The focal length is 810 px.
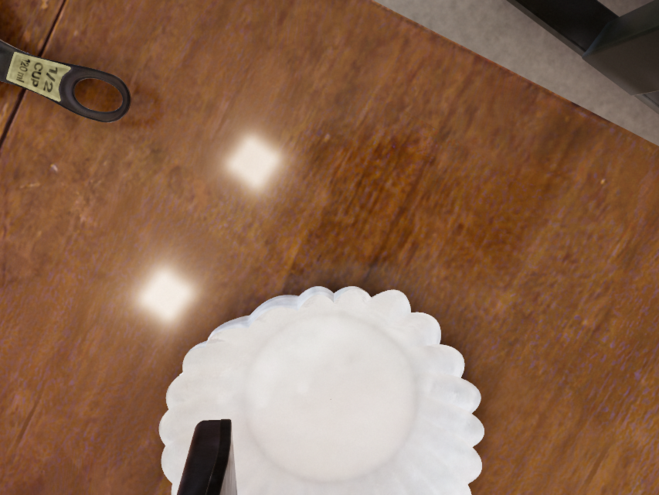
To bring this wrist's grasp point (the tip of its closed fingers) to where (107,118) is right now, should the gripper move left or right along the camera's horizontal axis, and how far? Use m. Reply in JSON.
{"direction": "left", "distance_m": 0.129}

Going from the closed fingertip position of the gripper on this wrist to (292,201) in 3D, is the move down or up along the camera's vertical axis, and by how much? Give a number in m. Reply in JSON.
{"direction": "up", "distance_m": 0.061}

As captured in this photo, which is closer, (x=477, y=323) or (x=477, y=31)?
(x=477, y=323)

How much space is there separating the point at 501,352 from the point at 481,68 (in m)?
0.144

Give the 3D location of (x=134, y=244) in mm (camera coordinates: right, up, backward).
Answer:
(-101, 1, -418)

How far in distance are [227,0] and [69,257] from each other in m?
0.154

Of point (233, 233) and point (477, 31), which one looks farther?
point (477, 31)

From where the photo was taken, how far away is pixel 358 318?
16.49 inches

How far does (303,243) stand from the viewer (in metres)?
0.416

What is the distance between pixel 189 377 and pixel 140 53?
16.3 centimetres

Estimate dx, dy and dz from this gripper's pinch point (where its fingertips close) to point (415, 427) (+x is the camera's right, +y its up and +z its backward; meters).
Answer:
(0.019, -0.056, -0.257)

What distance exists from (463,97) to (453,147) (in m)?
0.025

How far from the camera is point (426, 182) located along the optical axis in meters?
0.412

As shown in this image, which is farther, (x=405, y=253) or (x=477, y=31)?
(x=477, y=31)

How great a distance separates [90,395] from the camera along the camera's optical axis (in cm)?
42.7

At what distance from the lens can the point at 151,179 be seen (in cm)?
41.4

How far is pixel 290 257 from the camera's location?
1.369 ft

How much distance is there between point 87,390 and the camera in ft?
1.400

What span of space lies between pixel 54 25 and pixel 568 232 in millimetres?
280

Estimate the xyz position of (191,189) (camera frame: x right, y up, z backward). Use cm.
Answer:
(-7.1, 2.9, -41.4)

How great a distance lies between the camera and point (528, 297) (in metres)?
0.417

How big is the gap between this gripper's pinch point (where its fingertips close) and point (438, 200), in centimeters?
25.6

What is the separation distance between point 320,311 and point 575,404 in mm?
141

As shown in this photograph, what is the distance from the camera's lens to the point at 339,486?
0.428 meters

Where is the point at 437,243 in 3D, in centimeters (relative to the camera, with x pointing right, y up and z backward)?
(5.5, 0.2, -41.5)
